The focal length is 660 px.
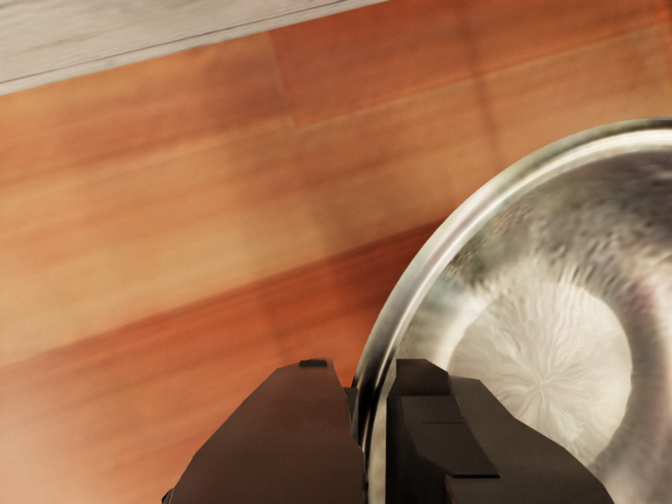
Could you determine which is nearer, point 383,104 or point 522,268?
point 522,268

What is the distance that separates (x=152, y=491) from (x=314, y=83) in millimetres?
92

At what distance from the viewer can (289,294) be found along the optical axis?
14.2cm

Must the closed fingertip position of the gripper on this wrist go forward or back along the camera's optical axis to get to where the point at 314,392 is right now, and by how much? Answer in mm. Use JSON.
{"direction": "back", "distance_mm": 19}

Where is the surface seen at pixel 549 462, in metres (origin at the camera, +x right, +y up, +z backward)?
(0.020, -0.020, -0.063)

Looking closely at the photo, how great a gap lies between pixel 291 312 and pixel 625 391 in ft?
0.227

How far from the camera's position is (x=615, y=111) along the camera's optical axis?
0.517ft

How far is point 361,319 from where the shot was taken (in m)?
0.147

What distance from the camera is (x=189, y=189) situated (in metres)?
0.133

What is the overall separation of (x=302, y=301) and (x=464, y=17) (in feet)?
0.233

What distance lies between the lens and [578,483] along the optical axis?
57 mm

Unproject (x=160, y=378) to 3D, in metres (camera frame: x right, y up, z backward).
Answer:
(-0.036, -0.026, -0.137)

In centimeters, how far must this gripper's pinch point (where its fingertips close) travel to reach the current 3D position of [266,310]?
5.0

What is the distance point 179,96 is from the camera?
131 mm

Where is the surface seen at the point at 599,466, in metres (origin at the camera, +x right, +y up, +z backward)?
(0.052, -0.042, -0.132)

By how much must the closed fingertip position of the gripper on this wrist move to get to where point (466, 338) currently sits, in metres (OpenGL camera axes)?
(0.020, 0.013, -0.023)

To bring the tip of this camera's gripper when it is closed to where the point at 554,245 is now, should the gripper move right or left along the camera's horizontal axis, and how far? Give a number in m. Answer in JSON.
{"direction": "right", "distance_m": 0.036}

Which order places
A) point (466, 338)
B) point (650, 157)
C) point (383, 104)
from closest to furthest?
point (650, 157) < point (466, 338) < point (383, 104)

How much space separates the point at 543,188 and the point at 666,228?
0.097ft

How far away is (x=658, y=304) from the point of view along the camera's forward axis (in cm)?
12.8

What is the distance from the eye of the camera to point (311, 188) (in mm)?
140

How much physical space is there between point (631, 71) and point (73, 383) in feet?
0.467

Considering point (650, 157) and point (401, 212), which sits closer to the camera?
point (650, 157)

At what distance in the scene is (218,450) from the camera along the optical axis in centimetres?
6.4

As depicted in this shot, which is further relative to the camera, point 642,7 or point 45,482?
point 642,7

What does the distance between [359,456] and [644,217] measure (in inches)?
3.18

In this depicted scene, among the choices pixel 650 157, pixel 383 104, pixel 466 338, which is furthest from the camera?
pixel 383 104
